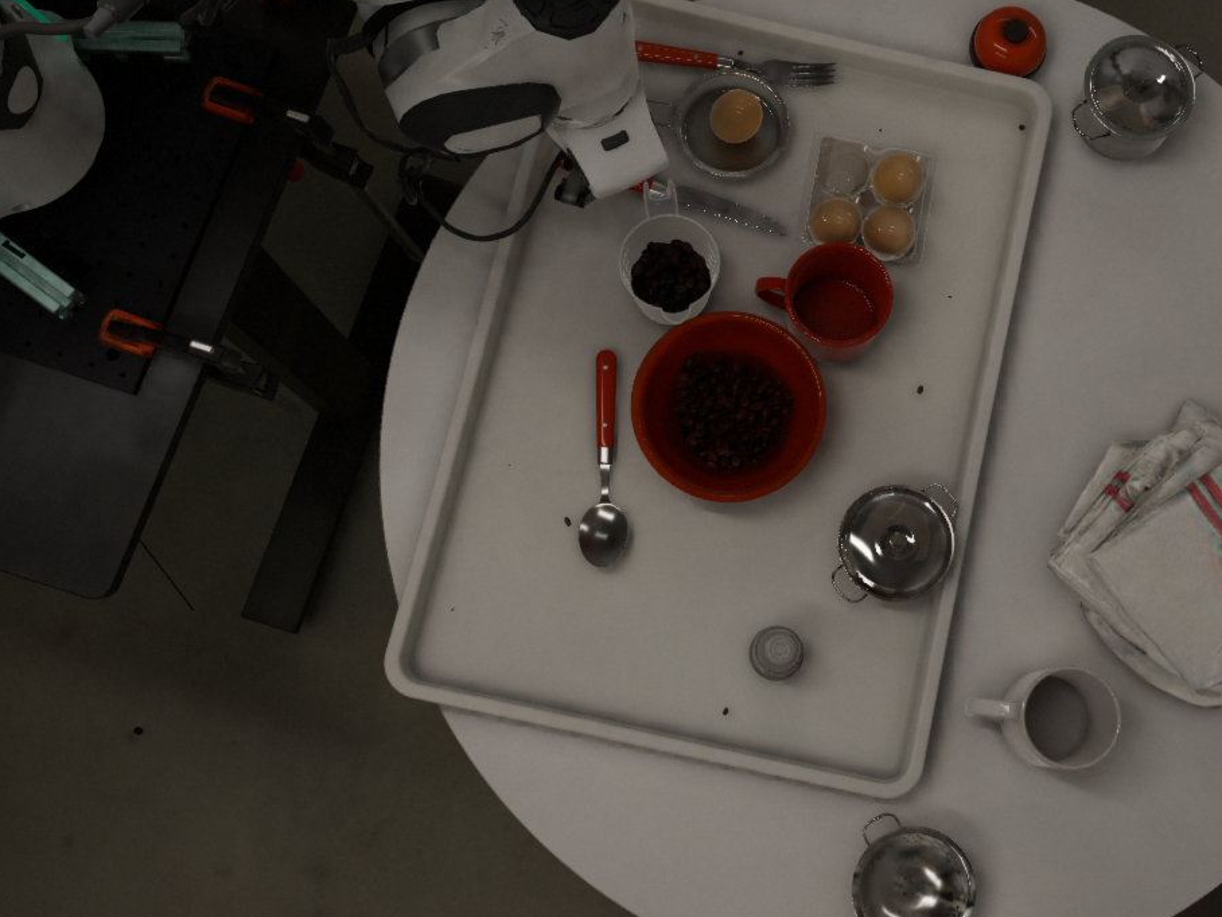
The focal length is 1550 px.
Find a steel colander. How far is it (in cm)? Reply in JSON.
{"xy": [888, 863], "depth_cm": 128.5}
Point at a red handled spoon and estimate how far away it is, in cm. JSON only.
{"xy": [596, 541], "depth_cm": 131.1}
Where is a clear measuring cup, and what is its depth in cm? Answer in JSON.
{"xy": [633, 264], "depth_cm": 133.5}
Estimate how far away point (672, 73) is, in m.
1.402
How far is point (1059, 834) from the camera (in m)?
1.311
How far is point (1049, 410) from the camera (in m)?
1.378
